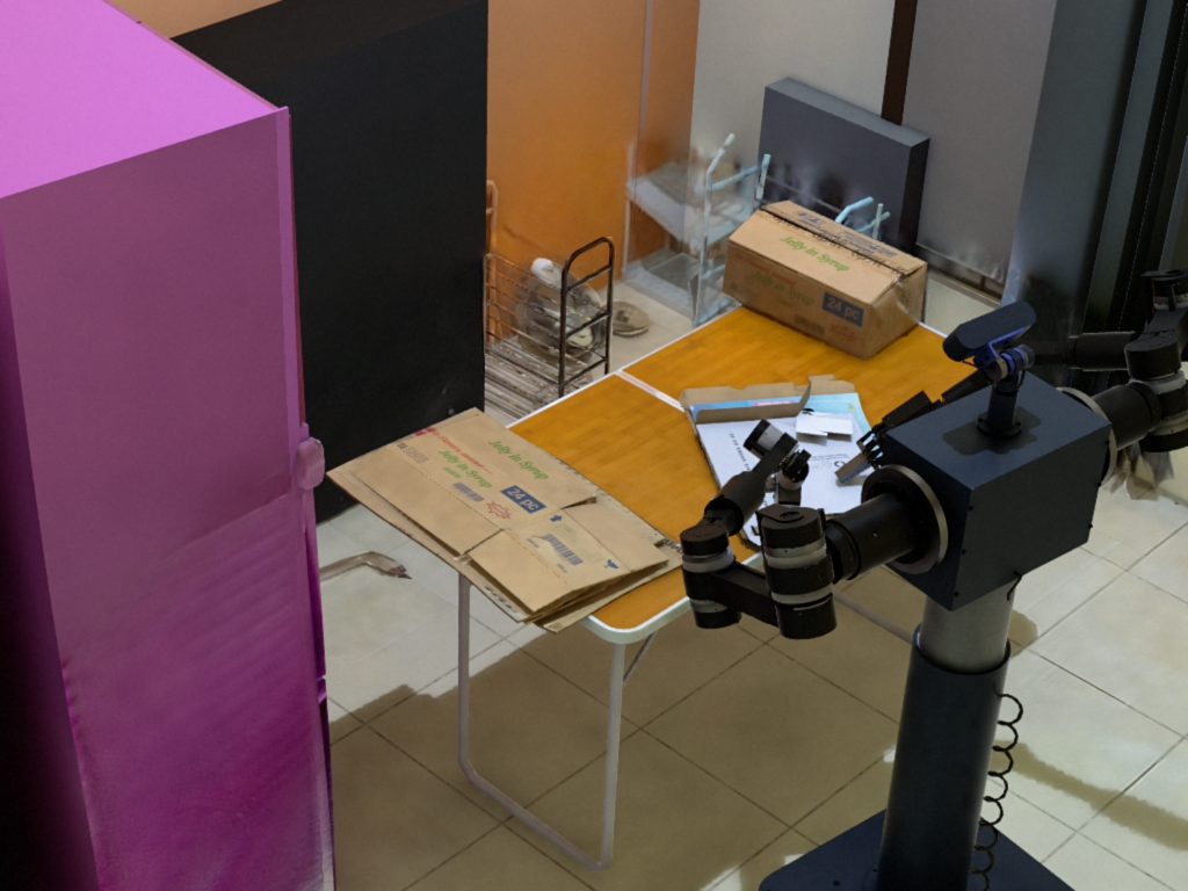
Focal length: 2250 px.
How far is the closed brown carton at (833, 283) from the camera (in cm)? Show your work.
Physical size ≈ 43.0 cm
Edge pixels: (729, 237), (918, 322)
Size in the image = √((918 - 729)² + (322 - 237)²) = 207 px
Distance from the camera = focal length · physical size / size in the image = 2250 · 43.0 / 207 = 467.4 cm
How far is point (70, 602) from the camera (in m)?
3.394
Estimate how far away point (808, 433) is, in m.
4.243
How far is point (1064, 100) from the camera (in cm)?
503.3
